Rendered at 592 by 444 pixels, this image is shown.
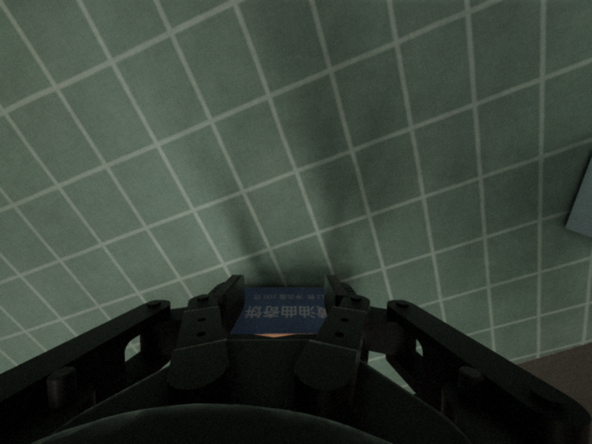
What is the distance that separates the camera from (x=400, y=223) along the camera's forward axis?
0.536 ft

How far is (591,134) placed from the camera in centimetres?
14.3

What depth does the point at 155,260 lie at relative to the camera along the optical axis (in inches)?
6.82

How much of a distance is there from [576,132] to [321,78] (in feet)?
0.537

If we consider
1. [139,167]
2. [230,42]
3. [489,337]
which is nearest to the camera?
[230,42]

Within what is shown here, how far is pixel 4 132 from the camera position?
141mm

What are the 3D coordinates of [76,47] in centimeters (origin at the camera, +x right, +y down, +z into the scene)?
(-12.2, -9.7, 12.6)

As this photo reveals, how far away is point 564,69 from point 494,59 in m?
0.042

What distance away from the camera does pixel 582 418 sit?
4.5 centimetres

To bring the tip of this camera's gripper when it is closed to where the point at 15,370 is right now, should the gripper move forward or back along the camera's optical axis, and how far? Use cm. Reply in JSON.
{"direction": "back", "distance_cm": 8.6}

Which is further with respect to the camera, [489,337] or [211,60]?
[489,337]

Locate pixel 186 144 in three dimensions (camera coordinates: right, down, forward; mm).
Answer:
(-70, -49, 144)

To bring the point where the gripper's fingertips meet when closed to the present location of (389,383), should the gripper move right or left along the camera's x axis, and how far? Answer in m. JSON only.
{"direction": "right", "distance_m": 0.030}

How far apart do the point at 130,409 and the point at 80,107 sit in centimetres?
16.9

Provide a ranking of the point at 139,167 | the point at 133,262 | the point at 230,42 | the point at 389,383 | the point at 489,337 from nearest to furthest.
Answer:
the point at 389,383 < the point at 230,42 < the point at 139,167 < the point at 133,262 < the point at 489,337

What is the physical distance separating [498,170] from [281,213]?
0.147 metres

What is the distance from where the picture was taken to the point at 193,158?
147 mm

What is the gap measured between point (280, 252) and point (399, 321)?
0.099 metres

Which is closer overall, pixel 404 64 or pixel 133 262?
pixel 404 64

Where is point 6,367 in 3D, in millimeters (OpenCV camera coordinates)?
(-273, 137, 213)

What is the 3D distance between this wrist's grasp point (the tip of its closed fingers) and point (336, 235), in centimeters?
5.6

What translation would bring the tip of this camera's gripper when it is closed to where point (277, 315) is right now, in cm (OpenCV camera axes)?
(-0.5, 1.8, 0.5)

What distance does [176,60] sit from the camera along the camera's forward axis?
128 millimetres

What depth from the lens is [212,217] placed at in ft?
0.528

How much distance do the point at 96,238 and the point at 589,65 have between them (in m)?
0.333

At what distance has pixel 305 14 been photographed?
12.1cm

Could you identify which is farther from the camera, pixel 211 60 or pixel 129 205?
pixel 129 205
